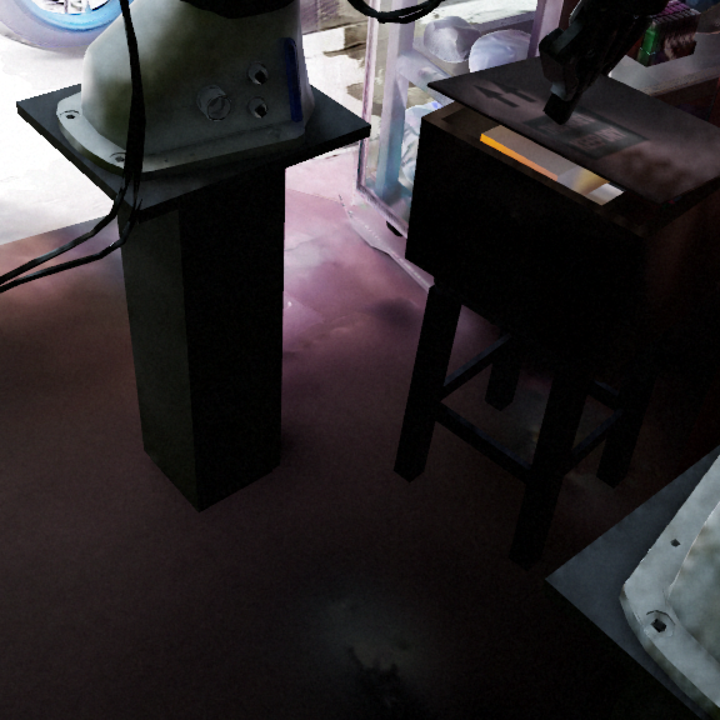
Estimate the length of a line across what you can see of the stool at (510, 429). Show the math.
Real size: about 27.5 cm
Endpoints: (405, 408), (632, 455)
Apparent size = sqrt((632 - 405)^2 + (455 - 408)^2) = 232 px
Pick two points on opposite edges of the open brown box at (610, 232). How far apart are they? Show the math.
Real size: about 32.1 cm
Endpoints: (418, 143), (718, 282)
Apparent size = sqrt((718 - 418)^2 + (282 - 143)^2) = 331 px
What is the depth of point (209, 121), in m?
0.831
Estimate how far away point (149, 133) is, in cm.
80.8
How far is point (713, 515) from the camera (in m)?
0.519
